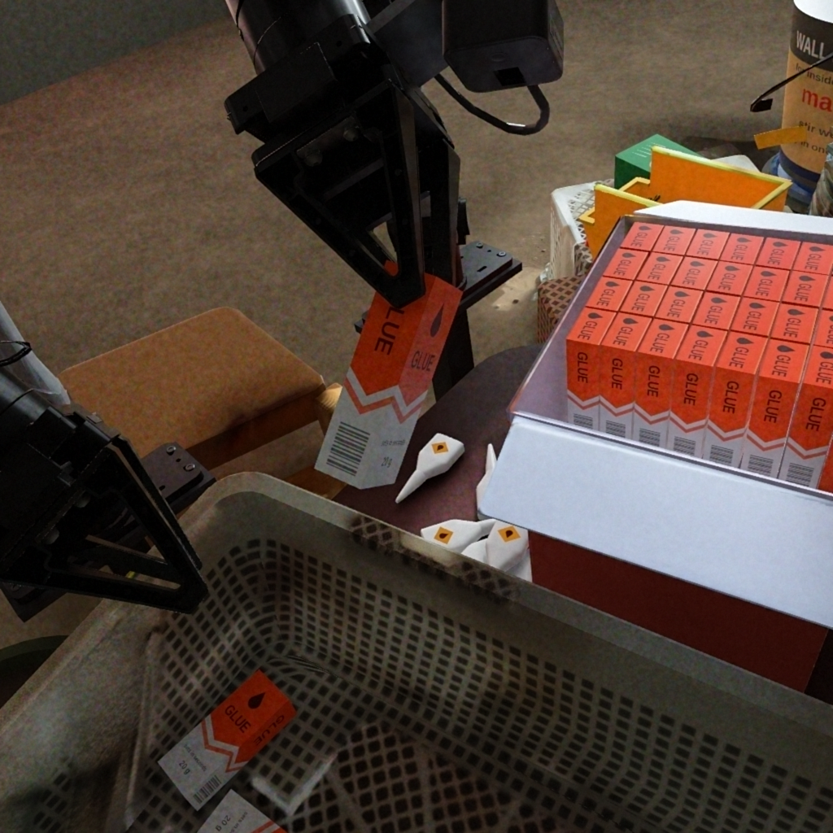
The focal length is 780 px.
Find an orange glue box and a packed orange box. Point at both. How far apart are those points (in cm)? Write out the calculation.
Orange glue box: at (202, 755), depth ≈ 55.0 cm
Packed orange box: at (577, 365), depth ≈ 53.9 cm
Difference in the image plane ≈ 38.0 cm
Depth difference = 55.0 - 53.9 = 1.1 cm
Straight-line distance = √(difference in the image plane² + depth difference²) = √(38.0² + 1.1²) = 38.0 cm
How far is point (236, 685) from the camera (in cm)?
61.0
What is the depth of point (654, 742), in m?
0.442
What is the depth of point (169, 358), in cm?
108.6
